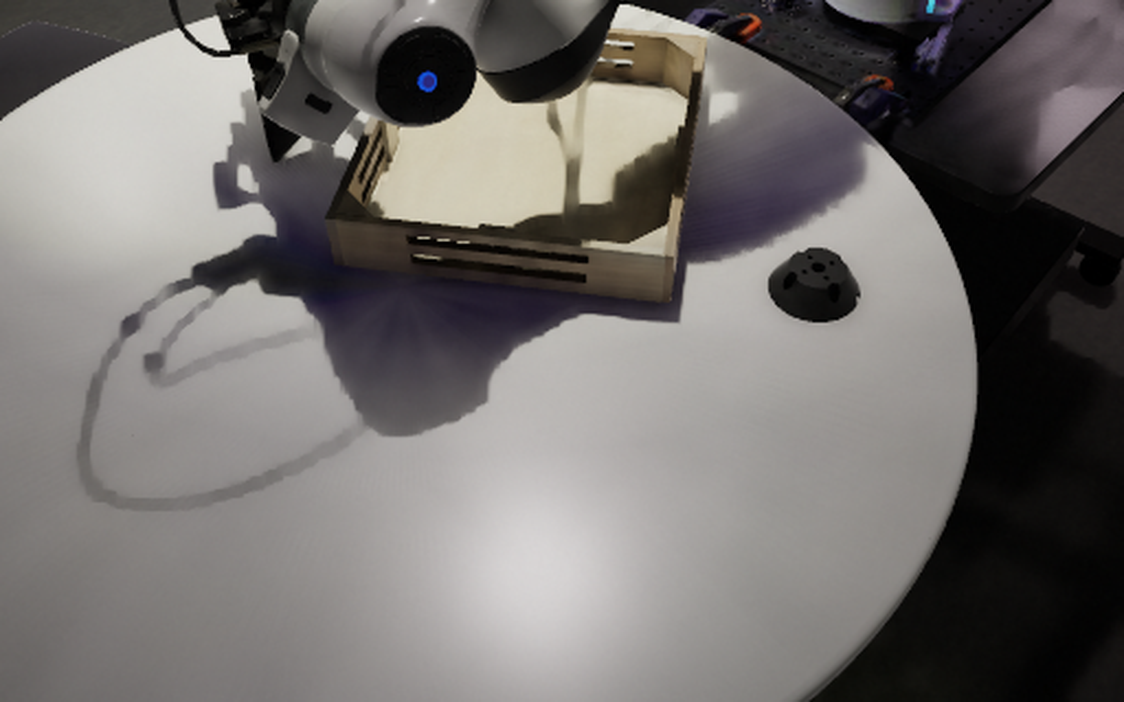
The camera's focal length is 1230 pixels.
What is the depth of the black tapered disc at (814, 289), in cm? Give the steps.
Actual span: about 6.3 cm
Endpoints: (790, 256), (837, 320)
Apparent span = sqrt((837 - 790)^2 + (320 - 256)^2) = 79 px
Distance = focal length * actual span / apparent span = 1230 * 6.3 / 79 = 98.1 cm
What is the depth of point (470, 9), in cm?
83.1
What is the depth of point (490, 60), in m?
0.897
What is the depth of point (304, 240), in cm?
104.3
